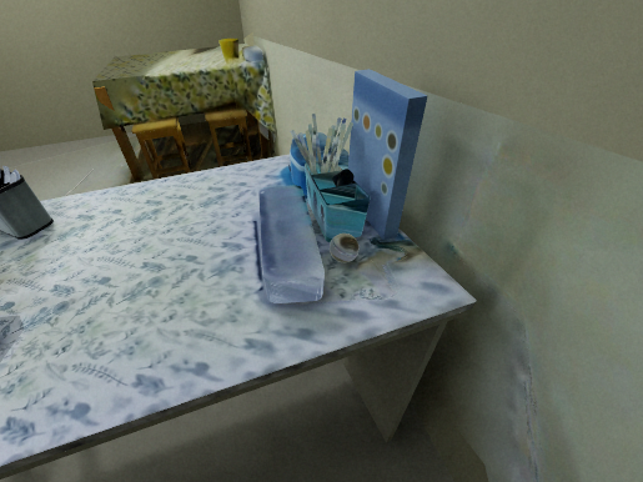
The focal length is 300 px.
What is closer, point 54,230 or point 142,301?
point 142,301

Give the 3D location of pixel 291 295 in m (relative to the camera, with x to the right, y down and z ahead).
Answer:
(-0.056, 0.096, 0.542)

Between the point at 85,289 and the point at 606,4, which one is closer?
the point at 606,4

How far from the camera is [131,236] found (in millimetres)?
687

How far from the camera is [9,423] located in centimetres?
39.8

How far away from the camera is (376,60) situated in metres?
0.825

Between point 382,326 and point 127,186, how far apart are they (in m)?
0.812

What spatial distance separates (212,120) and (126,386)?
2.026 m

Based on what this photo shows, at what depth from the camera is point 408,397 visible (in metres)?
0.817

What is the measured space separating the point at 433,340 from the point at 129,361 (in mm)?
549

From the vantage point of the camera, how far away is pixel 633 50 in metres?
0.359

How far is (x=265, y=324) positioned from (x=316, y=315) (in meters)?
0.090

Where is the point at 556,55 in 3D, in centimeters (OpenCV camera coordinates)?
(31.5, -25.3, 42.9)

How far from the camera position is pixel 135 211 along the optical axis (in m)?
0.760

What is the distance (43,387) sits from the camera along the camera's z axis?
0.434 metres

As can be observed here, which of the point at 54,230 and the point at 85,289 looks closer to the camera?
the point at 85,289

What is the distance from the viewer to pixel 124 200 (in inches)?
31.40
